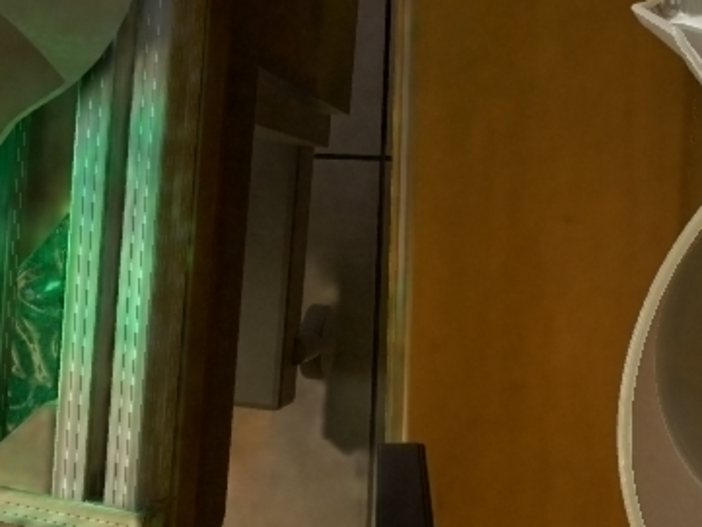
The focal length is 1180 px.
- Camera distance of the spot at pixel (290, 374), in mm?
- 1142 millimeters
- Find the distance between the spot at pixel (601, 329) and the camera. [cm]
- 34.4 centimeters
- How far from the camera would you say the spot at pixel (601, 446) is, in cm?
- 34.5 centimeters
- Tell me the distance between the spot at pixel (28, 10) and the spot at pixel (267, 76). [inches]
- 8.5 inches
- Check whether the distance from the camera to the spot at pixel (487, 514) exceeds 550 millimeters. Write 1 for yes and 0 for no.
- 0
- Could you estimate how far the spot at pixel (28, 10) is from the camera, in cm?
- 42.1 centimeters
